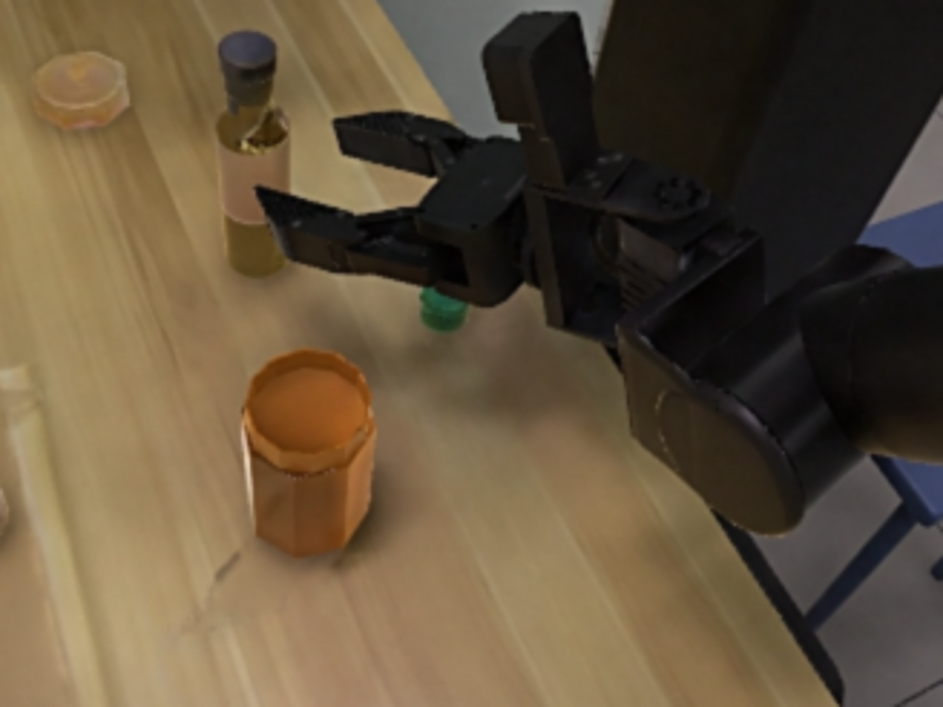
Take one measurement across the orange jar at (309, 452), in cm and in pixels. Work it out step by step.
Actual size: about 6.6 cm
Edge pixels: (244, 458), (373, 447)
Apparent size = sqrt((373 - 244)^2 + (458 - 447)^2) = 129 px
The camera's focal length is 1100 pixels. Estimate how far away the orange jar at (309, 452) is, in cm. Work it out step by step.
Depth = focal length * actual size / apparent size = 1100 * 6.6 / 129 = 56.3 cm
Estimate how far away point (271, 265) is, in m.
0.736
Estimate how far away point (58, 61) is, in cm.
83.0
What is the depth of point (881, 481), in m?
1.561
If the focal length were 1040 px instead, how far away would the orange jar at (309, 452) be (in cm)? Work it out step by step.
Depth = focal length * actual size / apparent size = 1040 * 6.6 / 129 = 53.2 cm
